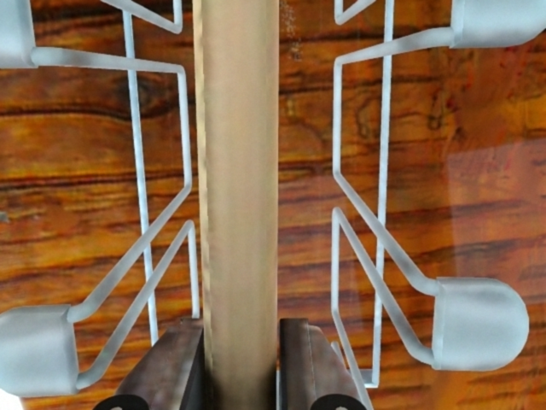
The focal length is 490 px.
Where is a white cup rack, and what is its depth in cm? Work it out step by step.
Position in the image: (226, 243)
Edges: (199, 205), (277, 205)
Apparent span = 277 - 199 = 78 px
Real span ~ 1.4 cm
Distance from the camera = focal length * real span / apparent span = 490 * 1.4 / 78 = 8.8 cm
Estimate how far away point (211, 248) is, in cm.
8.7
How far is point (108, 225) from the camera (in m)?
0.310
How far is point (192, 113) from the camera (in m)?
0.292
